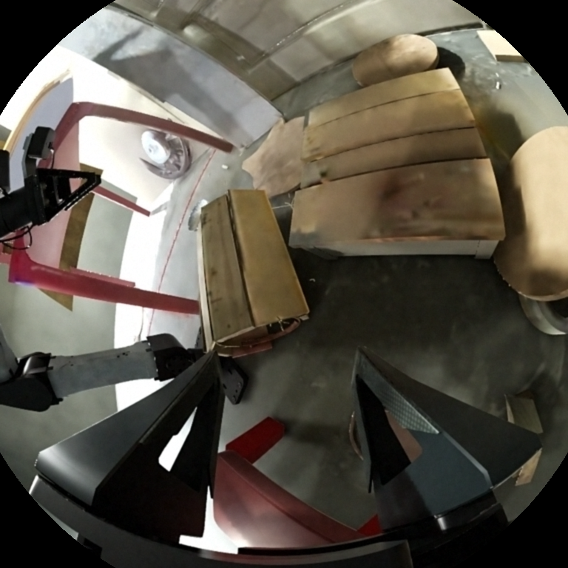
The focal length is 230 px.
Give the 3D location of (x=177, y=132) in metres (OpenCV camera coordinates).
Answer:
(-0.287, -0.409, 0.469)

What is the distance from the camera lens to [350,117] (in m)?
0.22

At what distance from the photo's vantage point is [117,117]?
0.35 meters

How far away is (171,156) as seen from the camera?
78.8cm

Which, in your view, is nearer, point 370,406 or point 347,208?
point 370,406

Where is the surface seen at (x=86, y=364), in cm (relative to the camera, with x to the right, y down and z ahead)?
(-30.8, 12.5, 24.3)

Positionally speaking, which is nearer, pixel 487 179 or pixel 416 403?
pixel 416 403

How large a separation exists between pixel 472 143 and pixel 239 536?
0.55 m

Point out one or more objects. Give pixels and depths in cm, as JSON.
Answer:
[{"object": "slatted wooden container", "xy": [239, 310], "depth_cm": 23.9}, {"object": "wooden crate", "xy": [431, 207], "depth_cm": 15.4}]

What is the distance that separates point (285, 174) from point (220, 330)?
307 millimetres

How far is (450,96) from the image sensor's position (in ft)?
0.44

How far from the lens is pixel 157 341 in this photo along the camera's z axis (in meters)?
0.35

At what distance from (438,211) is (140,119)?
66.1 cm

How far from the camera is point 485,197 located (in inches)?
4.75

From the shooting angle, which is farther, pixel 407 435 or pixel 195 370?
pixel 407 435

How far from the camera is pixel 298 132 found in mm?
388

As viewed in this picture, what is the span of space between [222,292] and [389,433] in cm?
22.3

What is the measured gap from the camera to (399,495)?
0.138ft
